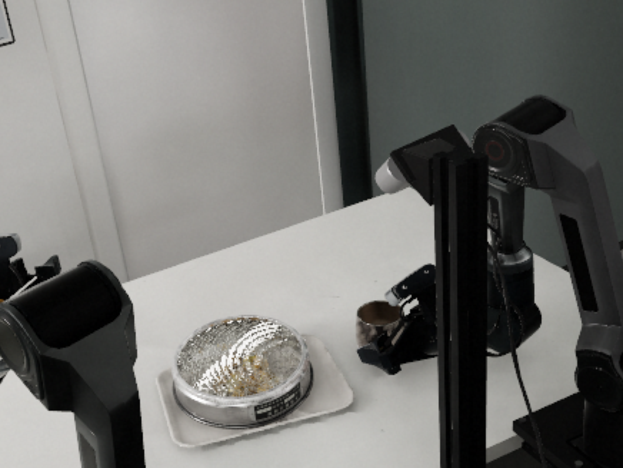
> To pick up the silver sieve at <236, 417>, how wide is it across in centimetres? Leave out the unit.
20.7
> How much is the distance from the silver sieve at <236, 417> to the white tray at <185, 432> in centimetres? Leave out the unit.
7.7
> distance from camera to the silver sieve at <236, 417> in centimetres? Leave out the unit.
118.0
